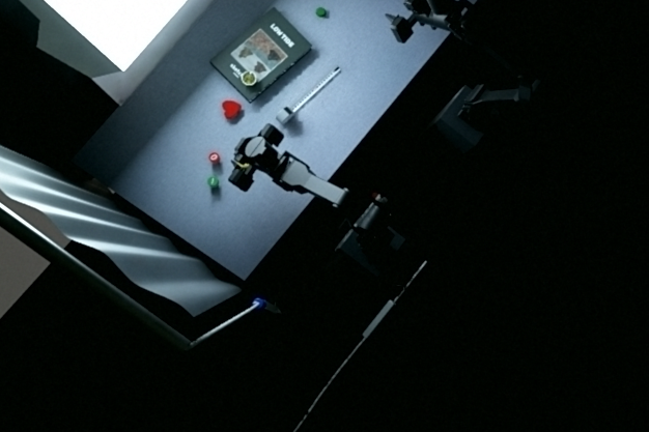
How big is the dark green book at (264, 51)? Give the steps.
Actual span: about 25.2 cm
Edges: (229, 82), (293, 26)
Span in pixels = sqrt((293 - 229)^2 + (82 - 26)^2) = 85 px
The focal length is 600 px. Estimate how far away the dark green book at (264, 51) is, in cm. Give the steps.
Depth = focal length * actual span / span in pixels = 600 * 25.2 / 85 = 177.9 cm
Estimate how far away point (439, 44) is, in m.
1.891
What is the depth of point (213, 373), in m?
2.317
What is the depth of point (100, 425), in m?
2.223
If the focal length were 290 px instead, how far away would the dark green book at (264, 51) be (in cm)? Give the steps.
Depth = focal length * actual span / span in pixels = 290 * 25.2 / 85 = 86.0 cm
